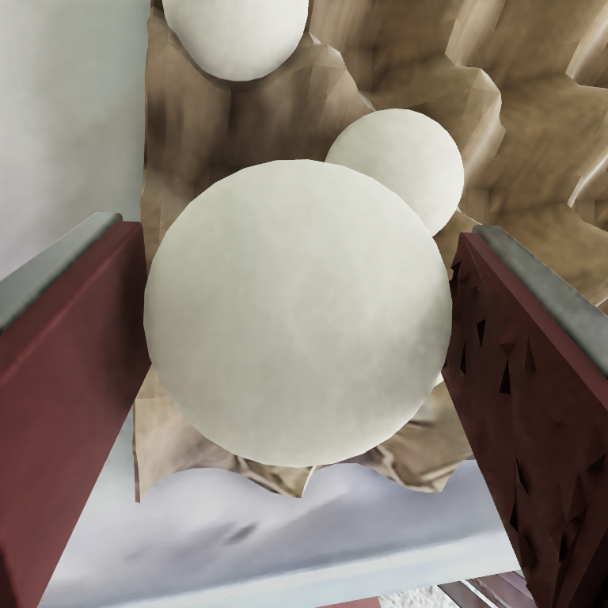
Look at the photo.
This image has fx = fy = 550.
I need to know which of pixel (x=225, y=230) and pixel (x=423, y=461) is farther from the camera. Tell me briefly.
Pixel (x=423, y=461) is more distant.
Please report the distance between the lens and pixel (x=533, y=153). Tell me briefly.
Roughly 7.8 inches.
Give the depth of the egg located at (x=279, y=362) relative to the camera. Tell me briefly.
2.2 inches or so.
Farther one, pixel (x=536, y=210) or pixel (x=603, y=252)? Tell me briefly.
Looks like pixel (x=536, y=210).
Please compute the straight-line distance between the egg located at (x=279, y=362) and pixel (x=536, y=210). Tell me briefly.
Around 7.0 inches, point to point.
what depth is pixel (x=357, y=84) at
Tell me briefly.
Estimated at 8.1 inches.
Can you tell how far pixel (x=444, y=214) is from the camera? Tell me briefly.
Close to 6.2 inches.
